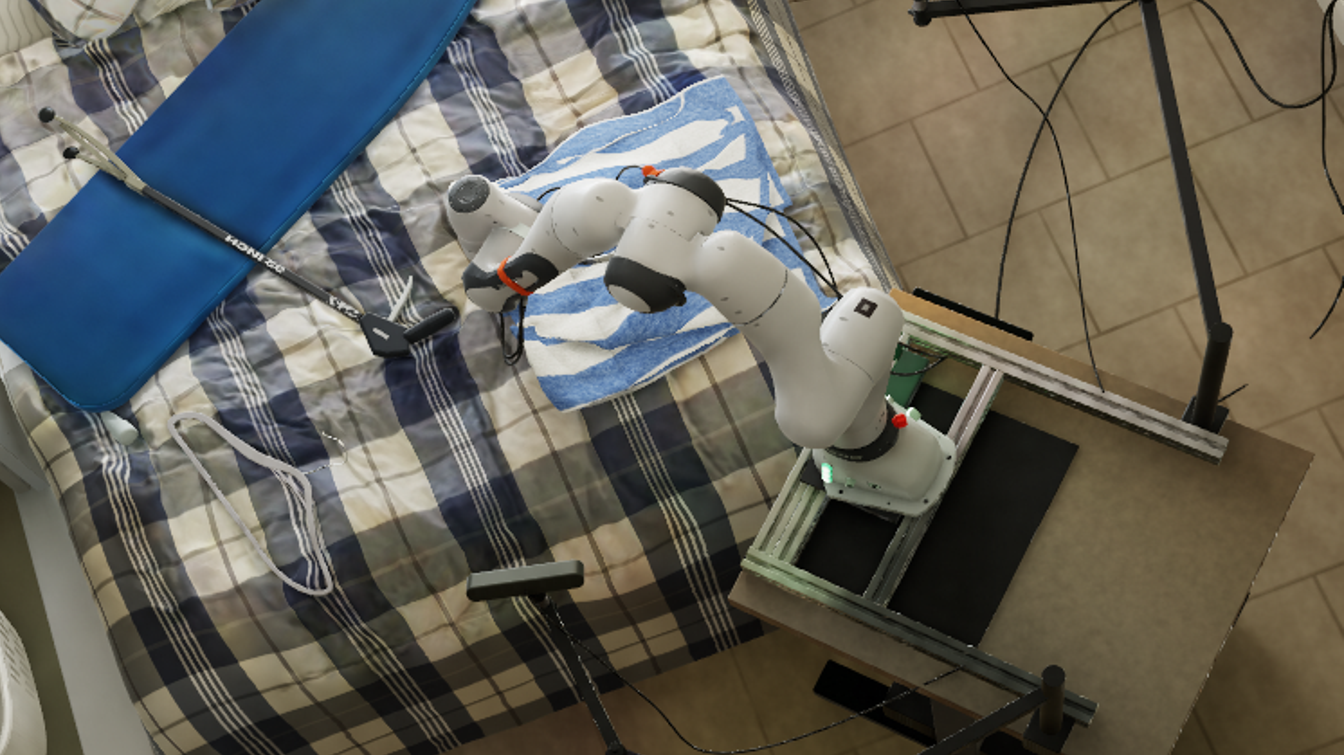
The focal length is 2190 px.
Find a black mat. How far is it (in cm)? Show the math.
Position in the image: (950, 566)
Edges: (938, 504), (1026, 549)
Size in pixels = √((1026 - 938)² + (549 - 504)²) = 99 px
Physical size ≈ 15.3 cm
Distance from the camera = focal length · physical size / size in pixels = 2190 · 15.3 / 99 = 338.5 cm
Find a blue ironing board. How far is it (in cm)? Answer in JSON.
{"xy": [388, 31], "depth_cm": 406.2}
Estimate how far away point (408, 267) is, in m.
3.92
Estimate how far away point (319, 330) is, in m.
3.90
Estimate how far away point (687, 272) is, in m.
3.06
